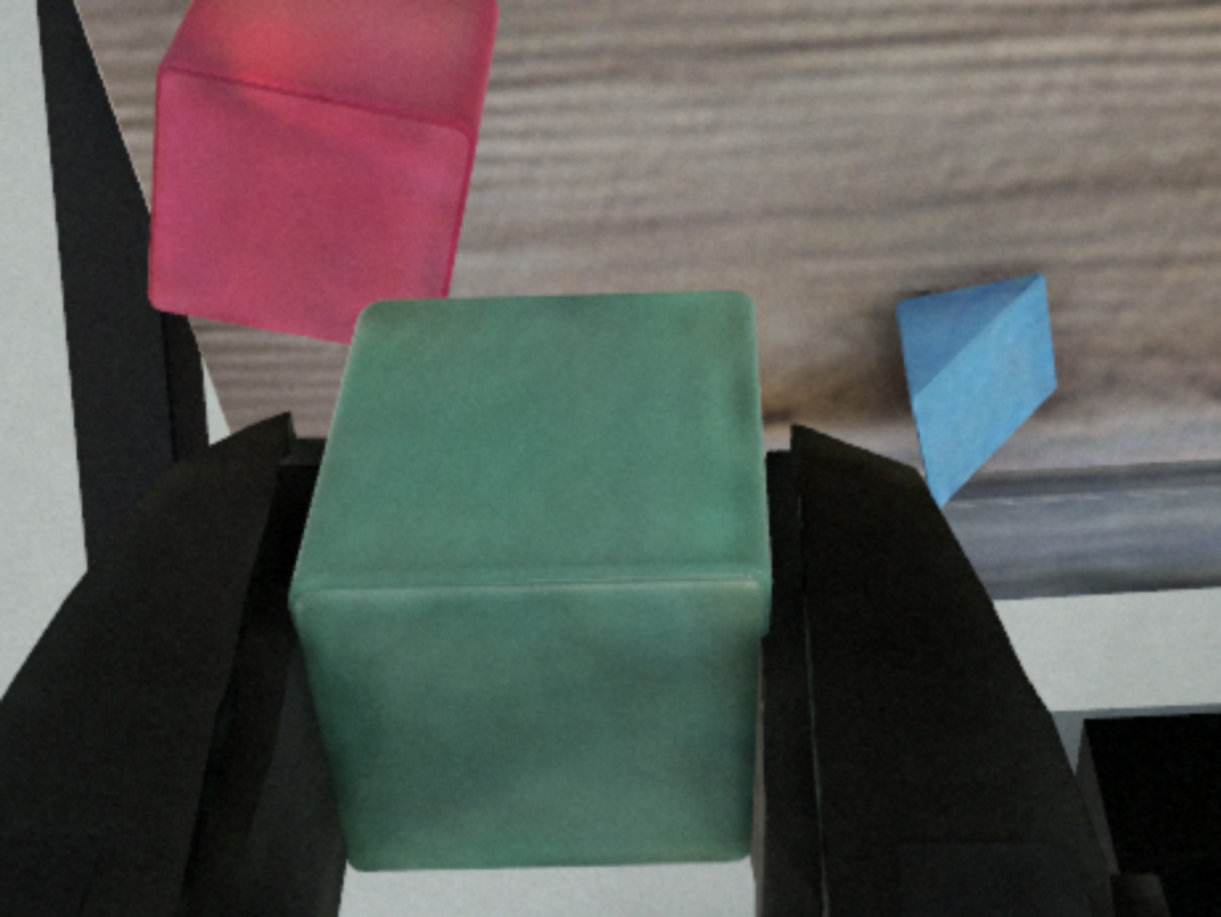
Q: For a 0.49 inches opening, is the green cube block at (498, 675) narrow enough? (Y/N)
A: N.
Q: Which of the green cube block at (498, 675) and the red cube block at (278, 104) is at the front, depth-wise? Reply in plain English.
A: Pretty sure it's the green cube block.
